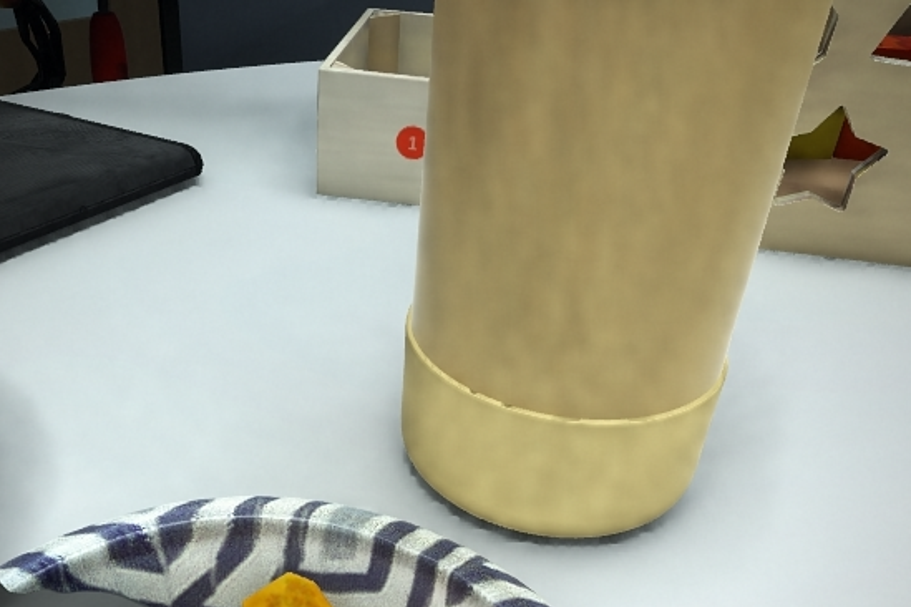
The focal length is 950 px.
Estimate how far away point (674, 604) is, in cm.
25.1
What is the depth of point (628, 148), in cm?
20.2
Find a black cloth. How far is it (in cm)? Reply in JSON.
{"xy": [27, 184], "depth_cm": 41.6}
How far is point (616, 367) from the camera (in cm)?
23.3
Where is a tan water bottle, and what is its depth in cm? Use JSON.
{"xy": [639, 193], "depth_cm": 20.7}
